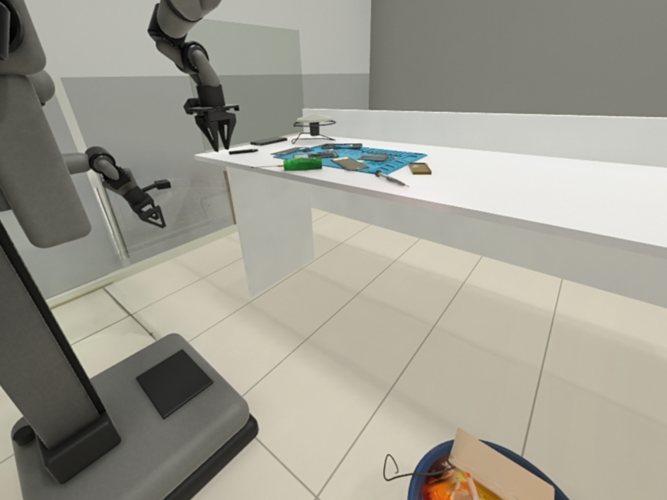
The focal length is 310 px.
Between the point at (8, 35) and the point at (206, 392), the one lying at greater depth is the point at (206, 392).
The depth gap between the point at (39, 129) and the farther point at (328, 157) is 55.8cm.
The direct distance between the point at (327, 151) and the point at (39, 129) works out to 82.0cm.
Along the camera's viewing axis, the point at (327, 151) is 113.9cm out.
